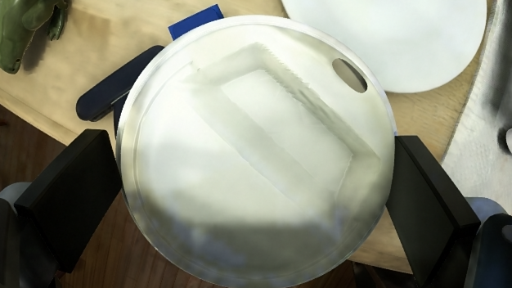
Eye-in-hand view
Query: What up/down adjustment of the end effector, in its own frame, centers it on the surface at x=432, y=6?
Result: up 4.0 cm
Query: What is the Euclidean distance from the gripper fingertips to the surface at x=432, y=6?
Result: 19.2 cm
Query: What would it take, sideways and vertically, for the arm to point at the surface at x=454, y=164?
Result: right 15.4 cm and down 7.6 cm
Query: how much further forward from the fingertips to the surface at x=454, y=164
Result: 8.9 cm
